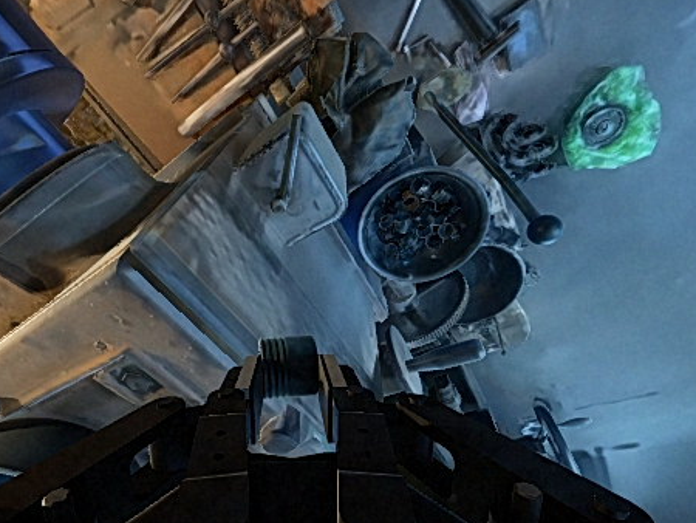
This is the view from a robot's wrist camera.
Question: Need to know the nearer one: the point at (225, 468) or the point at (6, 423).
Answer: point at (225, 468)

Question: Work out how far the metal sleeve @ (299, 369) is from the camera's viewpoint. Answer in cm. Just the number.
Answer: 14.2

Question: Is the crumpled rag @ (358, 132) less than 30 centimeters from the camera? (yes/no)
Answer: no

